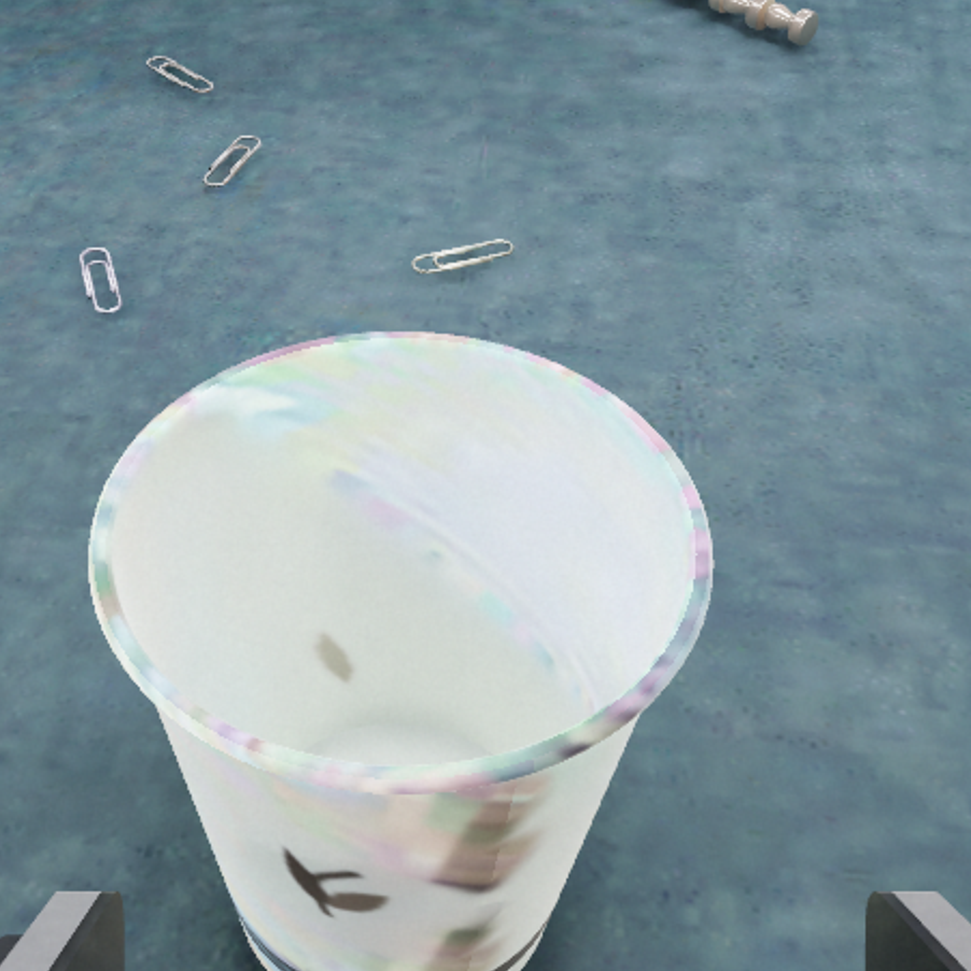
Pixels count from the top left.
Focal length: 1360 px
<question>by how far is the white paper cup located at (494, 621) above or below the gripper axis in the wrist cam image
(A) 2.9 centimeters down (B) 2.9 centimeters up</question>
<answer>B</answer>
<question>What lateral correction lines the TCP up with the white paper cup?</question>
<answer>0.3 centimeters right.</answer>
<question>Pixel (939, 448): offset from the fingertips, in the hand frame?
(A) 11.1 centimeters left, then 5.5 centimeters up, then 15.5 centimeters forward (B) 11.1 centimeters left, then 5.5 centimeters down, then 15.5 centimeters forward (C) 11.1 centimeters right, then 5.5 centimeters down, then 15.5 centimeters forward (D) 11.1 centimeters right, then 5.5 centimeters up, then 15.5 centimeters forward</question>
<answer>D</answer>
